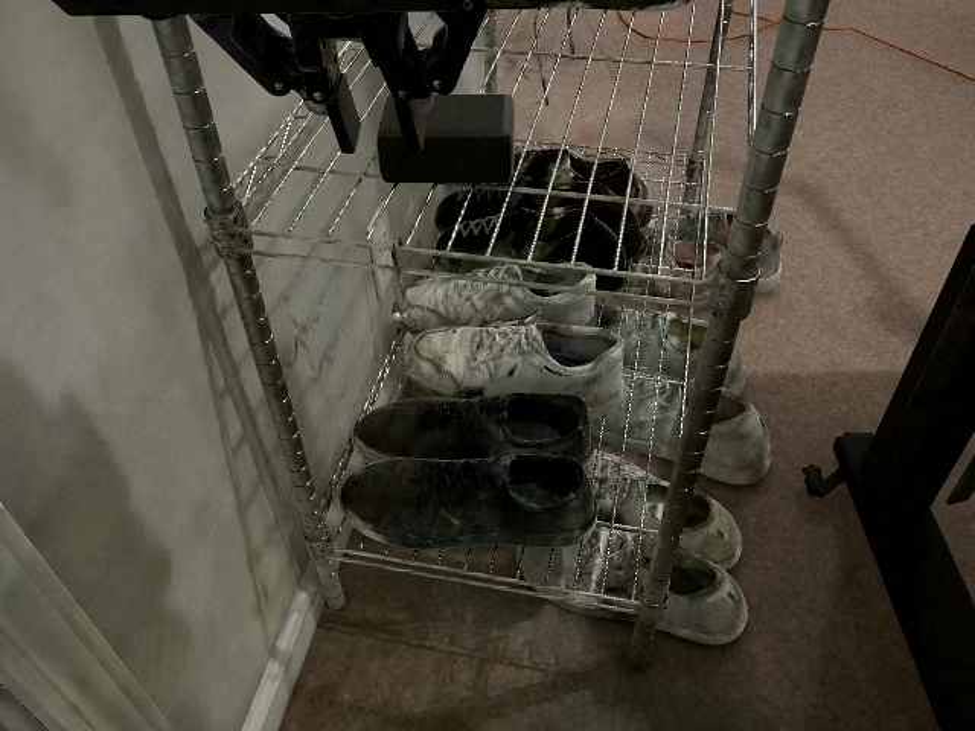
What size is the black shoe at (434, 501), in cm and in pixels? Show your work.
Actual size ≈ 28.3 cm
Edges: (340, 503), (597, 500)
Size in the image = sqrt((597 - 340)^2 + (503 - 500)^2) = 257 px
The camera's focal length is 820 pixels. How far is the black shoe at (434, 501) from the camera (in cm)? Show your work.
Distance from the camera = focal length * actual size / size in the image = 820 * 28.3 / 257 = 90.3 cm
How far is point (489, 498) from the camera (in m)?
0.867
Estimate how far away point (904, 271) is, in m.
1.464
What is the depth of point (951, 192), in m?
1.637
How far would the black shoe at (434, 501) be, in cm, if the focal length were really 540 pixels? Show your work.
Distance from the camera = focal length * actual size / size in the image = 540 * 28.3 / 257 = 59.5 cm
